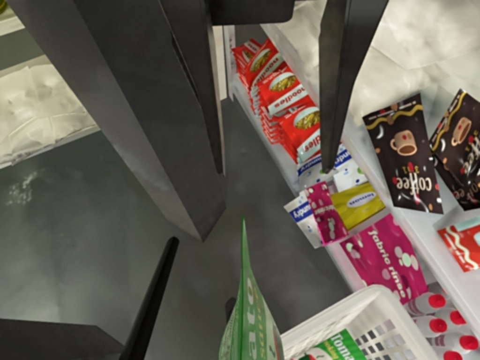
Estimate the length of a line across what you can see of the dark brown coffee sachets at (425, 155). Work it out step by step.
Actual span ≈ 21.4 cm
Opposite edges: (418, 93), (433, 213)
Apparent span = √((433 − 418)² + (213 − 93)²) = 121 px
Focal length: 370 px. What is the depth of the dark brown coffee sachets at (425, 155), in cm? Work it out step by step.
Distance from the camera = focal length × actual span ÷ apparent span = 370 × 21.4 ÷ 121 = 65.4 cm
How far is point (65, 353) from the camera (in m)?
0.745
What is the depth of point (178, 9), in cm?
12.9
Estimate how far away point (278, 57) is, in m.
1.021
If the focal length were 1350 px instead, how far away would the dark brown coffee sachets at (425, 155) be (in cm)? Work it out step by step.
Distance from the camera = focal length × actual span ÷ apparent span = 1350 × 21.4 ÷ 121 = 238.8 cm
